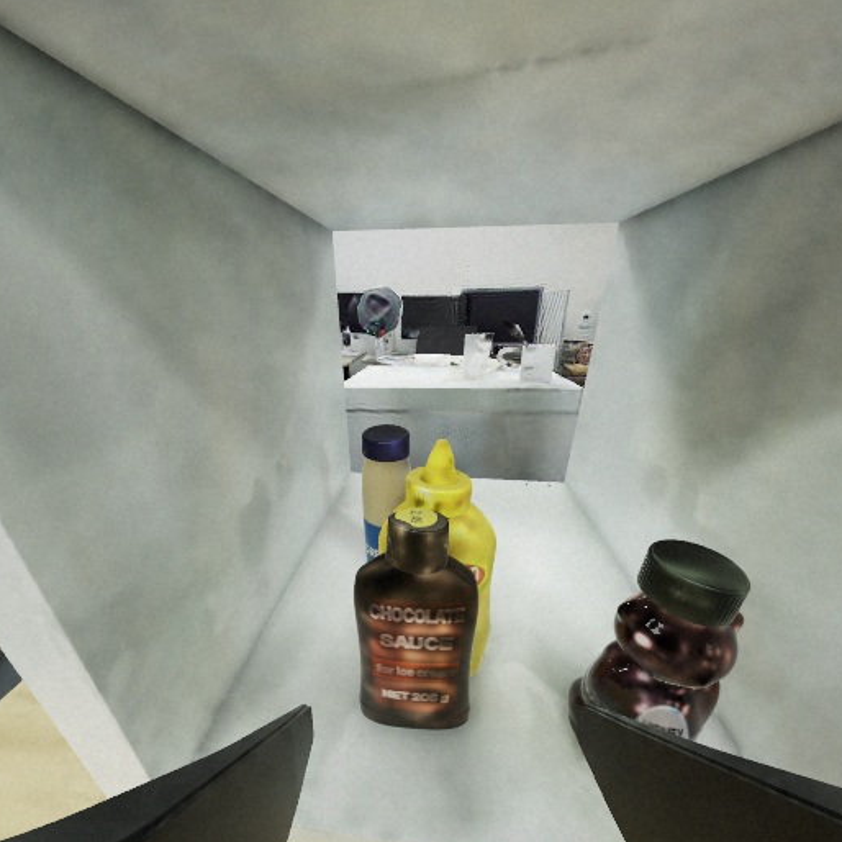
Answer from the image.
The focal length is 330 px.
the spot at pixel [623, 289] distance along gripper axis ... 31.7 cm
camera depth of the brown bottle at [431, 611] ... 17.0 cm
gripper move toward the spot at pixel [269, 0] ... 5.1 cm left, 19.7 cm up, 5.3 cm forward
hand lateral shift for the spot at pixel [46, 15] ... 12.0 cm left
lateral and vertical end effector move to the spot at pixel [623, 289] ... 22.6 cm right, 17.1 cm up
the spot at pixel [46, 15] vertical displacement from end effector boresight, wrist camera ... 19.8 cm up
